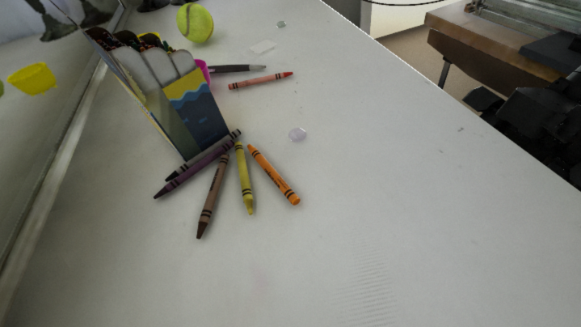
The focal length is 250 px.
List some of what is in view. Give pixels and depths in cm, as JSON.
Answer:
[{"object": "purple crayon", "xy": [174, 183], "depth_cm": 24.9}, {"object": "yellow crayon", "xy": [247, 197], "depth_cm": 22.2}, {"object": "orange crayon", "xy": [262, 162], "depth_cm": 24.8}, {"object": "tennis ball", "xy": [197, 23], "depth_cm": 44.5}, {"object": "crayon box", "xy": [185, 120], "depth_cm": 24.6}, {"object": "brown crayon", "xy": [213, 191], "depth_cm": 23.4}]

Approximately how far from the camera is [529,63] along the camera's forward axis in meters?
0.404

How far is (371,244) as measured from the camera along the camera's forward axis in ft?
0.610

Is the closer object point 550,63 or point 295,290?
point 295,290

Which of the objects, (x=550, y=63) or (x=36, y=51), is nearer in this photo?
(x=36, y=51)

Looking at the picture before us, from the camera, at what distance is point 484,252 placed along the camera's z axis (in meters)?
0.170

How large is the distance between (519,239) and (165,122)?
0.295 m

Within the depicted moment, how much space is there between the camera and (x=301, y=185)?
0.232m

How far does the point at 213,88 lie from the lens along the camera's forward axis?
370mm

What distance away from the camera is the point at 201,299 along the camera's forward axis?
0.180 meters

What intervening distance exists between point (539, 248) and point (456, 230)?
0.050 metres

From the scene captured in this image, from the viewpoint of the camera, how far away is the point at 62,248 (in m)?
0.228

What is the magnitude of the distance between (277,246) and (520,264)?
16.5 centimetres

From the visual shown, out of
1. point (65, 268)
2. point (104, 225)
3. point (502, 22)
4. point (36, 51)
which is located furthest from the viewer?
point (502, 22)

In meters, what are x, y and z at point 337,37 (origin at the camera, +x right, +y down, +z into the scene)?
(0.078, -0.207, 0.417)

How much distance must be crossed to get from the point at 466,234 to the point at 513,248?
2.8cm

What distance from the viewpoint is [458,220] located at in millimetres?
187

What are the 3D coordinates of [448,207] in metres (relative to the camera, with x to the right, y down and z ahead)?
(0.124, 0.035, 0.195)
